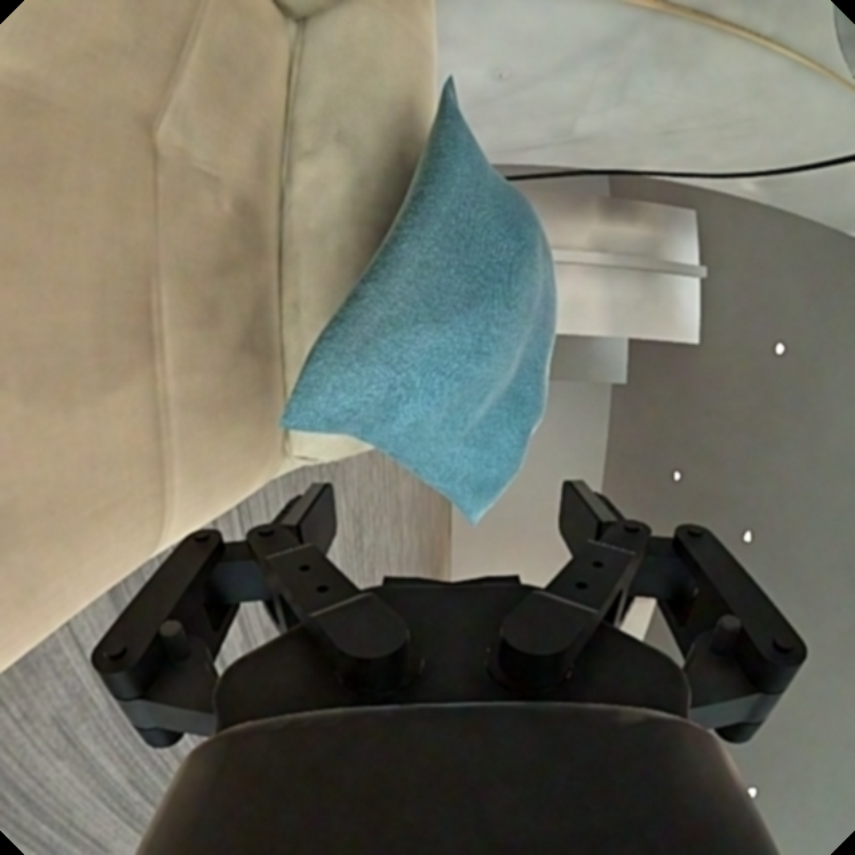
Tell me which way, left or right, the TCP should go for the spot at pixel (122, 565).
Left
How far off is the blue cushion at pixel (397, 384) from whoever took this picture (millimeters)?
About 301 millimeters
In the picture from the camera on the wrist, what's the up/down difference between the blue cushion at pixel (397, 384) and the gripper's direction line (millimeters)?
Up by 23 millimeters
Can you tell how far the spot at pixel (122, 565) is from the camera (millimeters)?
About 206 millimeters
If the end effector travels 200 millimeters straight along where it's pointed, does it stop short of the spot at pixel (226, 35)?
No
Before grasping the spot at pixel (226, 35), what lateral and vertical alignment move is needed (millimeters)?
Left by 181 millimeters, up by 337 millimeters
How close are the fingertips to the spot at pixel (237, 394), distance-wise (millimeters)?
About 229 millimeters
Left or right of the gripper: the blue cushion at pixel (397, 384)?
Left
